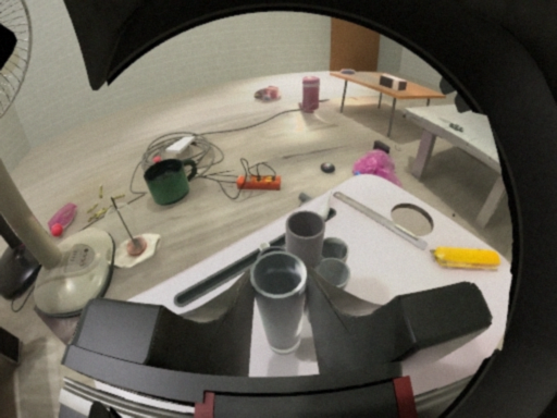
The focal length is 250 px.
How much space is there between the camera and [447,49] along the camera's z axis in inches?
0.46

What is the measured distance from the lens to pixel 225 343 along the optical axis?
73 mm

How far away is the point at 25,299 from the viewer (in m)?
0.48

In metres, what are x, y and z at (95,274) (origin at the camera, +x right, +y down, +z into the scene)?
(-0.527, 0.189, 0.551)

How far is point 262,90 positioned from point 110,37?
2.01 m

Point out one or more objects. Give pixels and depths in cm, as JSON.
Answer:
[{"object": "tissue", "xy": [150, 238], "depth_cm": 71.1}, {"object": "floor fan", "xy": [82, 259], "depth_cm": 56.3}, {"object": "green mug", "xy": [166, 192], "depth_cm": 79.2}, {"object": "pipe", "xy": [287, 299], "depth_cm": 12.5}, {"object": "low bench", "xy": [481, 137], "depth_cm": 66.9}, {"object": "orange power strip", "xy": [250, 180], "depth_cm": 88.8}]

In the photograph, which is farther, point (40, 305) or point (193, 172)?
point (193, 172)

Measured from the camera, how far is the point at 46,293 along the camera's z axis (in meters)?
0.47

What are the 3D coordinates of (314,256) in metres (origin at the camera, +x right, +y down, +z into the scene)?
(0.031, 0.040, 0.205)

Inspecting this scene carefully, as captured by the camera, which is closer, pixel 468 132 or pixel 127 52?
pixel 127 52

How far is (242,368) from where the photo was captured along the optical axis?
9.4 centimetres

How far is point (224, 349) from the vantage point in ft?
0.23

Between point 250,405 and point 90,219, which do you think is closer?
point 250,405

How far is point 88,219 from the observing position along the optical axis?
2.562ft

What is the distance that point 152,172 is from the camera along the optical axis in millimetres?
852

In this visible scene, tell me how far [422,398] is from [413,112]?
100.2 cm

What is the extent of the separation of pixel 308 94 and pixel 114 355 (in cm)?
165.0
